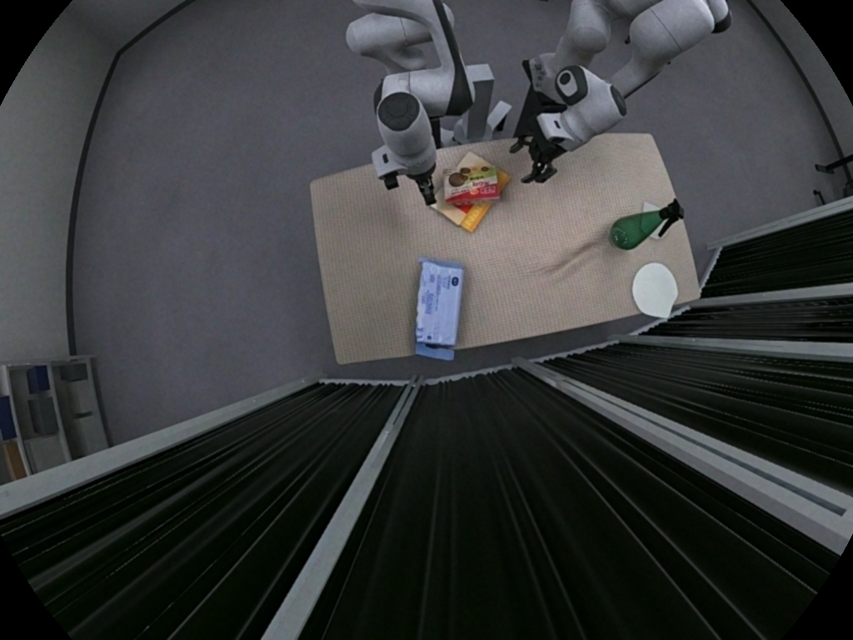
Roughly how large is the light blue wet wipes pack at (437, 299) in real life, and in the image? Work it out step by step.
Physical size ~ 25.3 cm
Endpoints: (432, 357), (441, 261)
Size in the image = sqrt((441 - 432)**2 + (357 - 261)**2) = 96 px
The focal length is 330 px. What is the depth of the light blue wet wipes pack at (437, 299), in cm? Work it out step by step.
Depth = focal length * physical size / size in the image = 330 * 25.3 / 96 = 87.0 cm
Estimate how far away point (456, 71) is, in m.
0.45
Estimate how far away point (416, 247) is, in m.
0.90
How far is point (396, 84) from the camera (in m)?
0.47
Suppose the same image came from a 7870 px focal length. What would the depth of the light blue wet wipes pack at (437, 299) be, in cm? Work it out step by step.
Depth = focal length * physical size / size in the image = 7870 * 25.3 / 96 = 2074.1 cm
